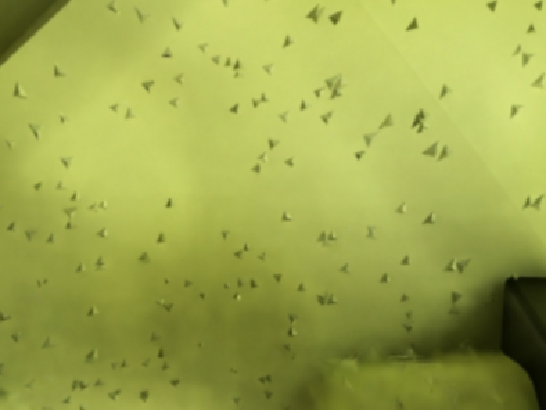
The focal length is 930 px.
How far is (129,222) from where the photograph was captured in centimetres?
7.9

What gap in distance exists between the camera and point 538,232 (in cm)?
8.2

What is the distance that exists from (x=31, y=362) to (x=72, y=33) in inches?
1.10

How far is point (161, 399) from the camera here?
0.086m

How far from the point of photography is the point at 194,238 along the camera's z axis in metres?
0.080

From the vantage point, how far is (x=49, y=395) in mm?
81

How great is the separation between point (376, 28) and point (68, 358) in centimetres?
3.8

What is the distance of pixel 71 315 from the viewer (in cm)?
7.9

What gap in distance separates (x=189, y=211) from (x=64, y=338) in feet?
0.050

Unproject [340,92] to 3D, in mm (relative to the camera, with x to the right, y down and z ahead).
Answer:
(6, -9, 77)

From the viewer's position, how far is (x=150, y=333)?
0.083 metres

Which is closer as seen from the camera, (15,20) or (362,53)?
(362,53)

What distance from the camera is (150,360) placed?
8.4 centimetres

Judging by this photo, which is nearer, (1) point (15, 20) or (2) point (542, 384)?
(2) point (542, 384)

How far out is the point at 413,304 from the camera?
0.272 ft

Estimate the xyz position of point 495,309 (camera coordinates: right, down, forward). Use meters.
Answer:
(0.020, 0.009, 0.083)

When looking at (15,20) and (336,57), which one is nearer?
(336,57)

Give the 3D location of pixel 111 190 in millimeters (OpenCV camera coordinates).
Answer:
(-13, -1, 77)
